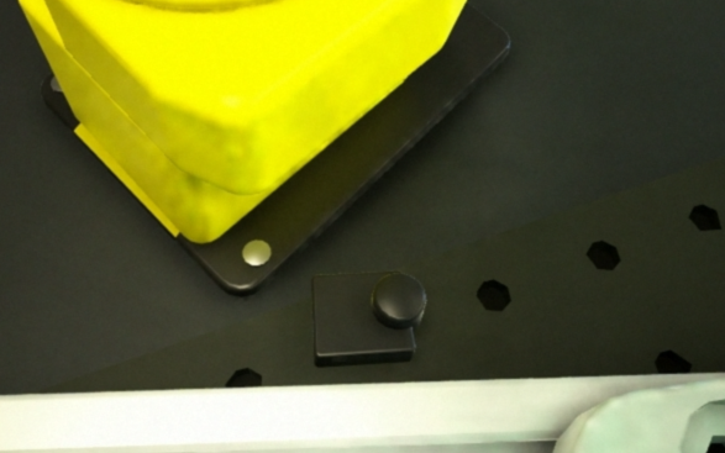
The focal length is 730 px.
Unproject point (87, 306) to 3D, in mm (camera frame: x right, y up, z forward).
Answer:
(-57, -17, 152)

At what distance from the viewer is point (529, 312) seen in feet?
0.472

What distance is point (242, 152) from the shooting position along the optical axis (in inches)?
4.28

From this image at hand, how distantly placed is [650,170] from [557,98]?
0.029 metres

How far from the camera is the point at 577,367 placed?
5.47 inches

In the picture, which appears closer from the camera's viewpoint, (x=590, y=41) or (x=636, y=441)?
(x=636, y=441)

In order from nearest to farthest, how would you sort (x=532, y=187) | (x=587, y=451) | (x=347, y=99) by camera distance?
1. (x=587, y=451)
2. (x=347, y=99)
3. (x=532, y=187)

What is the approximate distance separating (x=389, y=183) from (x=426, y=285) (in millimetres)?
33

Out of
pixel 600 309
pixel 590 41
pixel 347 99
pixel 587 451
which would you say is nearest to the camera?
pixel 587 451

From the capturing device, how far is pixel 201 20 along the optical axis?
108 millimetres

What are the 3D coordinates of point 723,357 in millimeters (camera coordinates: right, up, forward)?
(69, -25, 141)

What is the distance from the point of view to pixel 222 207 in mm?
148

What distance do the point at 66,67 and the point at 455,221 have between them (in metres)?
0.087

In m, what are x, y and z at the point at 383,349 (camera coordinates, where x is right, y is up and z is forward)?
(0.004, -0.022, 0.133)

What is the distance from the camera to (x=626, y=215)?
15.6cm

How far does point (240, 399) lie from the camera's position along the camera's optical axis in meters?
0.107

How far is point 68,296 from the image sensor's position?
15.3cm

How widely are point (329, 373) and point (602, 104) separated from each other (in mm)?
100

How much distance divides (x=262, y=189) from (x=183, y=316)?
4.6 cm

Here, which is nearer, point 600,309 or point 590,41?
point 600,309

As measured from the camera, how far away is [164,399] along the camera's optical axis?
0.106 meters

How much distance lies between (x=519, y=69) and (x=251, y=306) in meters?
0.092
